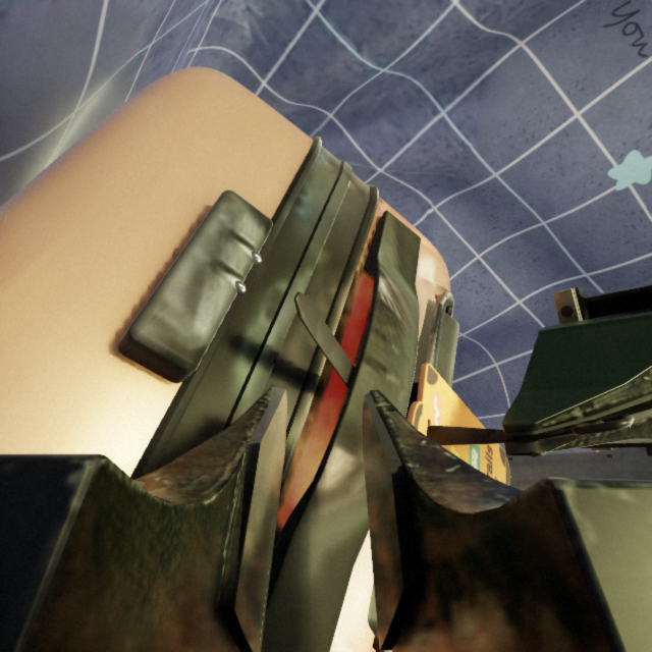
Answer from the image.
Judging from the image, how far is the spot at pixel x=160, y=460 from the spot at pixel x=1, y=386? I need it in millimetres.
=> 48
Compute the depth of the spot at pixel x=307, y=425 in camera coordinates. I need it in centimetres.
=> 18.4
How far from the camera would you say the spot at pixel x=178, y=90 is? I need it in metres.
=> 0.224
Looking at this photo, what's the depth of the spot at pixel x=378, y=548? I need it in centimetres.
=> 11.0
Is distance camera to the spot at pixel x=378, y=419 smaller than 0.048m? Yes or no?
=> no
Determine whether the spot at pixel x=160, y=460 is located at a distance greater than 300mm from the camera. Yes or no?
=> no
